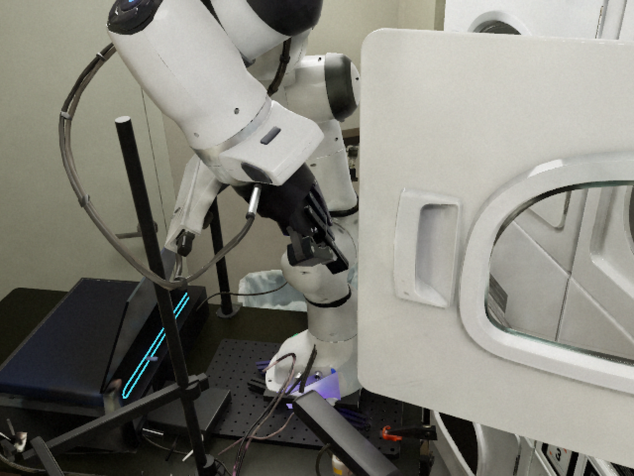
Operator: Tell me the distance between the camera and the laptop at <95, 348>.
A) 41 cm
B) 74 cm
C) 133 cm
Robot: C
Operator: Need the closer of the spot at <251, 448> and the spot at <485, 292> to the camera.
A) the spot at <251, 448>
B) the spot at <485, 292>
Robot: B
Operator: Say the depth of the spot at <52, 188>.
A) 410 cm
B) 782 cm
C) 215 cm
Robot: C
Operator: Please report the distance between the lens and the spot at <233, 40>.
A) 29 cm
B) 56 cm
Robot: B
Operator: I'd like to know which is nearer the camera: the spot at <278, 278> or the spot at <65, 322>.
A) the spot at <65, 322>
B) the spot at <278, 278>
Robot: A
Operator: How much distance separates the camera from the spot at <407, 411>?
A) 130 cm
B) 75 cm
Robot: A
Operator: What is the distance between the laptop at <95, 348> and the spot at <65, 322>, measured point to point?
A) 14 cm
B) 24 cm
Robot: A
